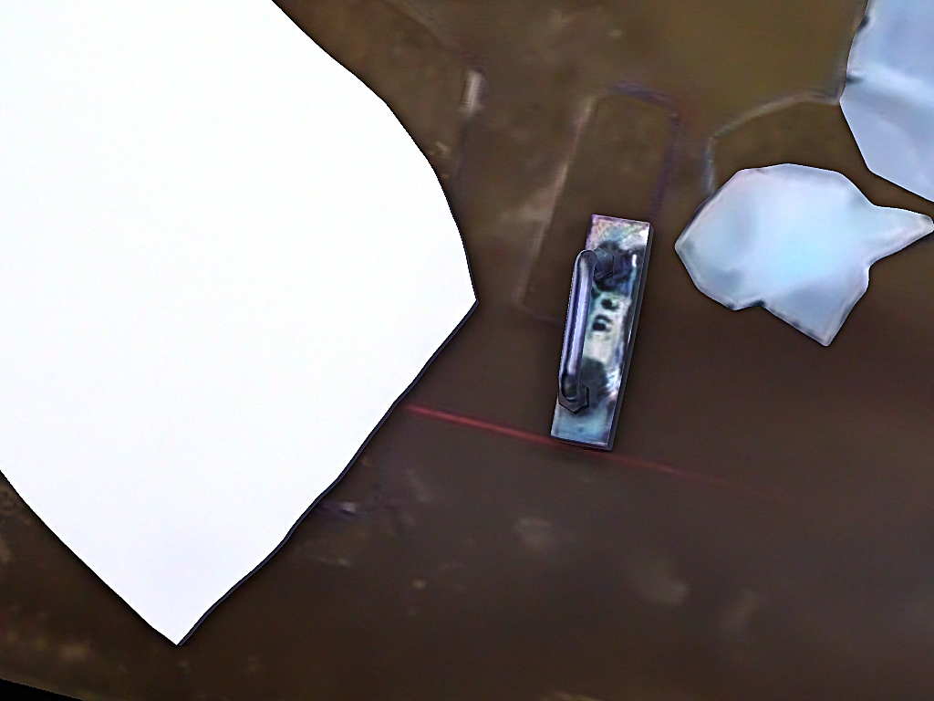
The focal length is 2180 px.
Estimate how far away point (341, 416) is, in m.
1.856
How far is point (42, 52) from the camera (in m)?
1.995
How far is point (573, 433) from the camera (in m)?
1.795
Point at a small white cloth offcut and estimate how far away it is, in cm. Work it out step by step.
Location: (811, 257)
Opposite edges: (703, 201), (868, 281)
Apparent size = √((868 - 703)² + (281 - 201)²) = 183 px
Real size ≈ 15.3 cm
Depth = focal length · real size / apparent size = 2180 · 15.3 / 183 = 182.3 cm
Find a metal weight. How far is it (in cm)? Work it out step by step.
Location: (621, 250)
Opposite edges: (581, 446), (619, 218)
Apparent size = √((619 - 581)² + (446 - 218)²) = 231 px
Real size ≈ 19.4 cm
Depth = focal length · real size / apparent size = 2180 · 19.4 / 231 = 183.1 cm
